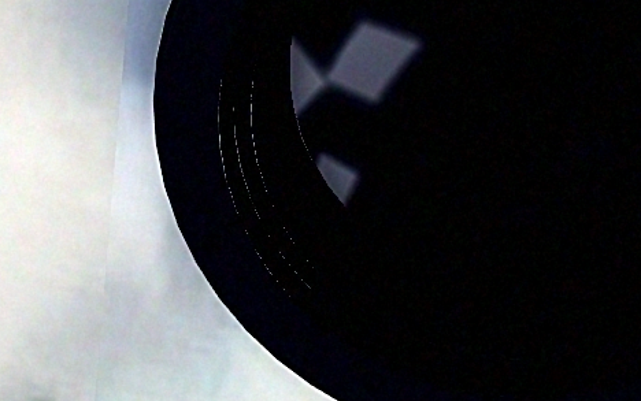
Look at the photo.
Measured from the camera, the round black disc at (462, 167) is 16 cm away.
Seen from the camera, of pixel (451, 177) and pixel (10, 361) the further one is pixel (10, 361).
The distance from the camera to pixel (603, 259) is 16 cm.
